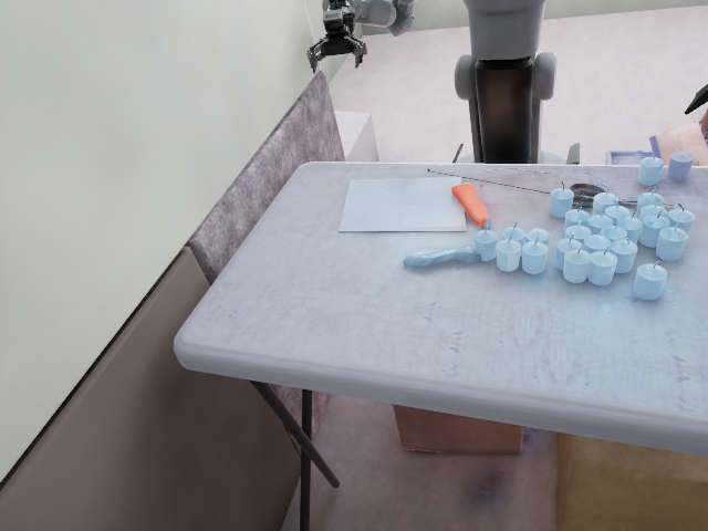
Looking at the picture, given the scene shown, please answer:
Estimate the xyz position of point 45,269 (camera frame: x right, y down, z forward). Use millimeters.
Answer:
(-398, 5, 666)

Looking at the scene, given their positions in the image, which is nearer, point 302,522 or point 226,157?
point 226,157

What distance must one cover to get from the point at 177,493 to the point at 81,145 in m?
0.626

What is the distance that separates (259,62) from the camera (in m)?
1.123

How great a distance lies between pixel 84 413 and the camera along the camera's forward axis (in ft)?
2.388

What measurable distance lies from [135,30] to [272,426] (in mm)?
908

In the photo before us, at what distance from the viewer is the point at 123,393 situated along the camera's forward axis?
2.609ft

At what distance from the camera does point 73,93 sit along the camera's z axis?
688 millimetres

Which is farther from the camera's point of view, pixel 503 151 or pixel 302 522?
pixel 503 151

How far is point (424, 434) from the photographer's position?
1.376 metres

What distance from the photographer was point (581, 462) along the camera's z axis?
91.7 cm

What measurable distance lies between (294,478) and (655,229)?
1088 mm

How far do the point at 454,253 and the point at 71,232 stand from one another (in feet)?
1.885

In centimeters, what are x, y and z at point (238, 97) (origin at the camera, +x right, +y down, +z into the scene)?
(-23.7, -34.3, 105.5)

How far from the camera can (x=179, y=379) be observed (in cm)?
92.2

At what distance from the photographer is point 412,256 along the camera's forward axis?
87.8 cm

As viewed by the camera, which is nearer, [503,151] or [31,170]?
[31,170]
